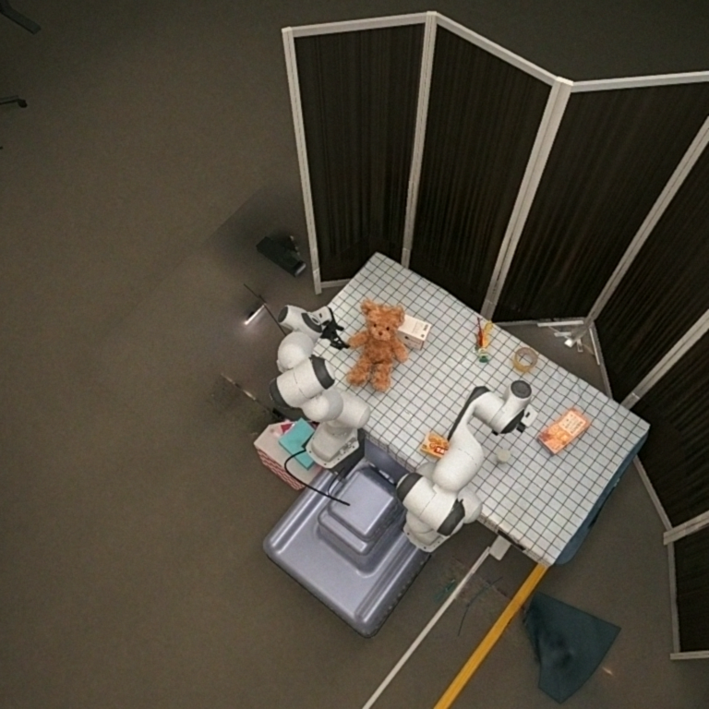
* **camera-to-teddy bear @ (x=383, y=324) distance (m):** 2.76
* **camera-to-dark teal sheet @ (x=575, y=646) distance (m):** 3.05
* **camera-to-long black box @ (x=275, y=249) distance (m):** 3.97
* **camera-to-pixel (x=528, y=608) distance (m):** 3.15
* **camera-to-pixel (x=609, y=485) distance (m):** 2.66
* **camera-to-pixel (x=292, y=378) distance (m):** 2.12
* **farther from camera (pixel (x=322, y=185) vs pixel (x=580, y=138)):** pixel (x=322, y=185)
* **viewer distance to pixel (x=559, y=434) (m):** 2.70
